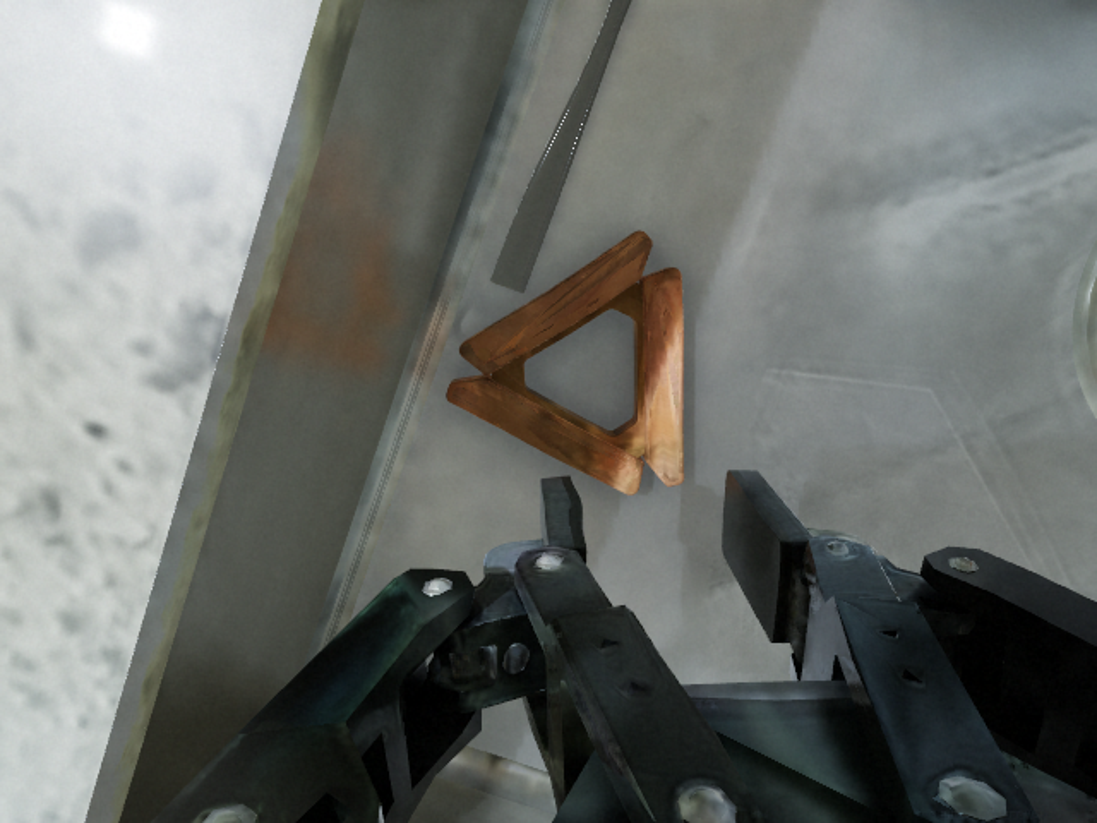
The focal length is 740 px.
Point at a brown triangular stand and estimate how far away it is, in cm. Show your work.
Location: (655, 408)
Opposite edges: (469, 362), (683, 362)
Size in pixels = 683 - 469 = 214 px
True size ≈ 7.2 cm
Depth = focal length · true size / size in pixels = 740 · 7.2 / 214 = 24.9 cm
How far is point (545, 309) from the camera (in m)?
0.24
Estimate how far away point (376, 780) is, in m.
0.10
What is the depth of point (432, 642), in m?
0.11
